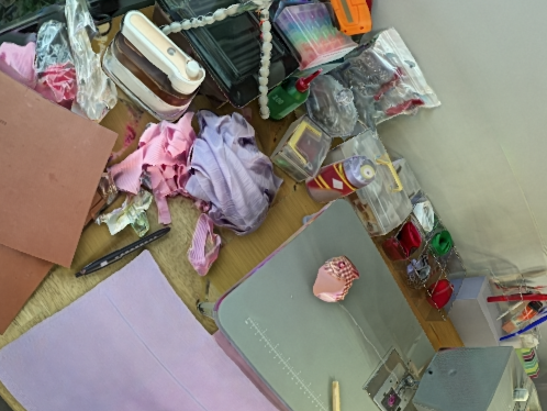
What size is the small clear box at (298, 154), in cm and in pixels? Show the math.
Physical size ≈ 8.8 cm
Edge pixels: (287, 172), (317, 127)
Size in the image = √((317 - 287)² + (172 - 127)²) = 54 px
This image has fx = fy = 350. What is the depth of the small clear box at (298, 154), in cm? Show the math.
Depth = focal length × physical size / size in the image = 350 × 8.8 / 54 = 57.0 cm
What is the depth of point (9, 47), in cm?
33.1
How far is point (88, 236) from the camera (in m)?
0.377
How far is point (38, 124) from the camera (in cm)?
32.4
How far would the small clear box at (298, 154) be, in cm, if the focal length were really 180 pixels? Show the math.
Depth = focal length × physical size / size in the image = 180 × 8.8 / 54 = 29.3 cm
